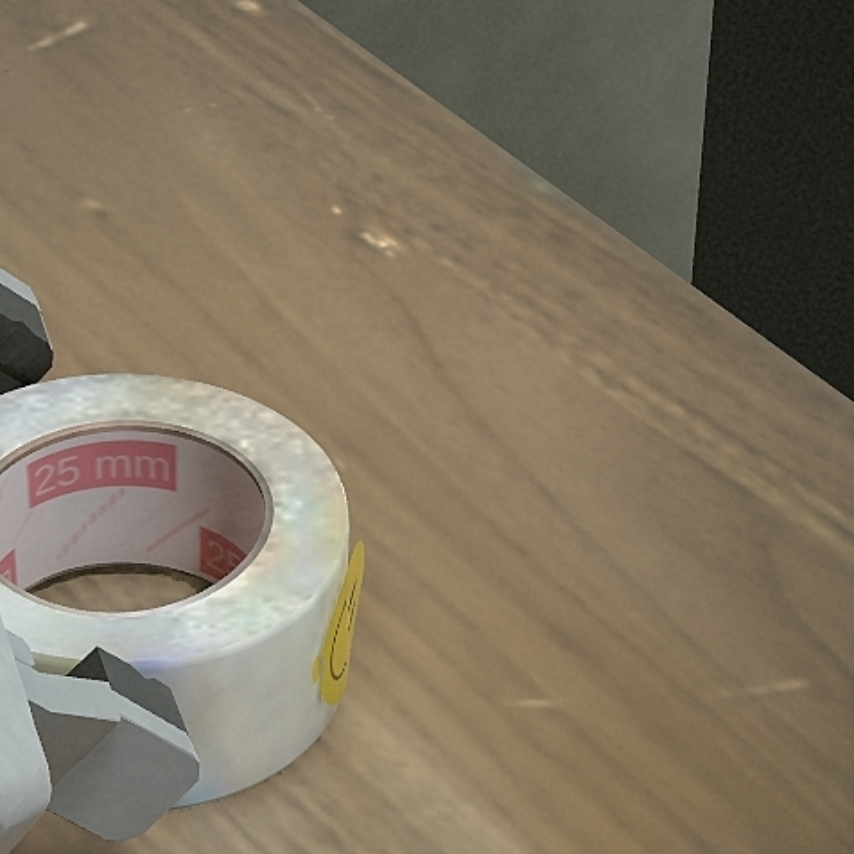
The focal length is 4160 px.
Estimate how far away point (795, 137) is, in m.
1.029
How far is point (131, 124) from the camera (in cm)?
73.0
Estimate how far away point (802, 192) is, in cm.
103.5
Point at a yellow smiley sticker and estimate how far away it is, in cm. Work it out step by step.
Pixel: (338, 623)
Endpoints: (328, 705), (350, 559)
Apparent size = √((350 − 328)² + (705 − 559)²) = 148 px
Actual size ≈ 2.2 cm
Distance = focal length × actual size ÷ apparent size = 4160 × 2.2 ÷ 148 = 61.8 cm
